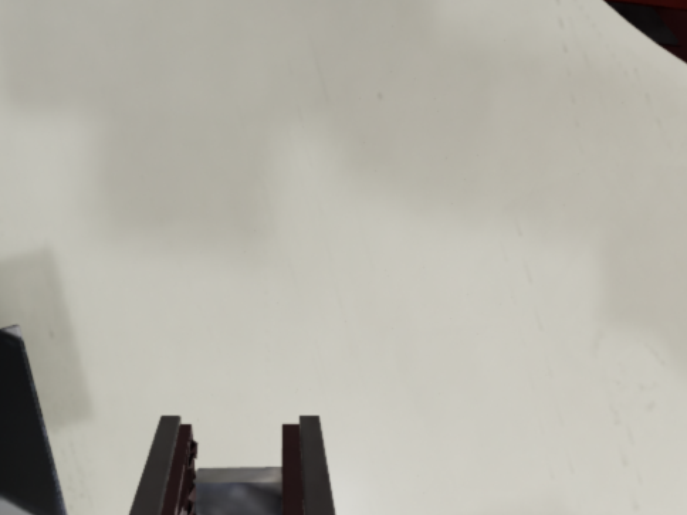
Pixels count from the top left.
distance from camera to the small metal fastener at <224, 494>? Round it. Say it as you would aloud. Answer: thirteen centimetres
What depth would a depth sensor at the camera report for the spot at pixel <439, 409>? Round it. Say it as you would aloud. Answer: thirty-three centimetres
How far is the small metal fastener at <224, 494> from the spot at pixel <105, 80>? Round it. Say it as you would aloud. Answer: twenty-four centimetres
